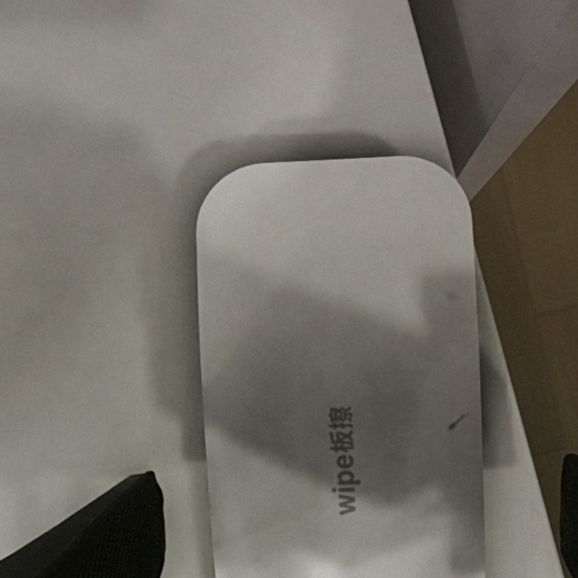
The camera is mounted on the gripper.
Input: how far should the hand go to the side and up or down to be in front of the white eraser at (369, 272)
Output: 0.0 inches to the right and 2.0 inches up to line up with the white eraser.
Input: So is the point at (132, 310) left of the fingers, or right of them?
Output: left
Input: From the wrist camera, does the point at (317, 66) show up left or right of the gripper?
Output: It's left for the point at (317, 66).
